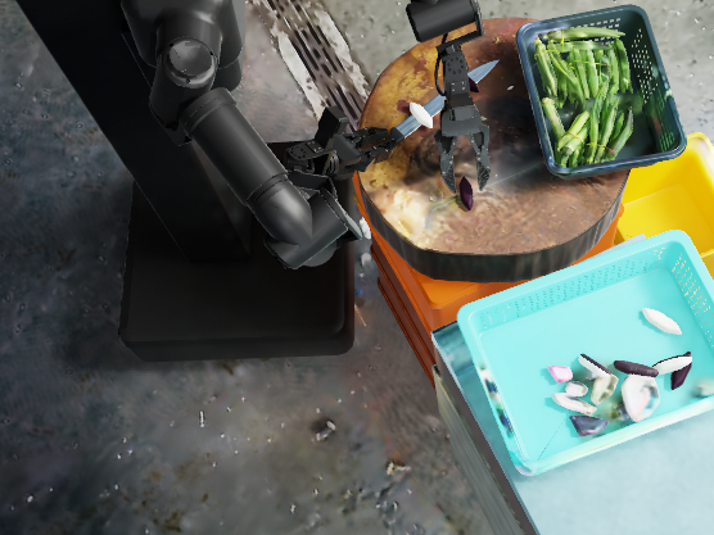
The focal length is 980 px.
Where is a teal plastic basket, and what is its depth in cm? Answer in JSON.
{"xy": [522, 406], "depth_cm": 169.0}
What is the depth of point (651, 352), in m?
1.702
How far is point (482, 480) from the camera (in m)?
2.060
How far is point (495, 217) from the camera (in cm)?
191.1
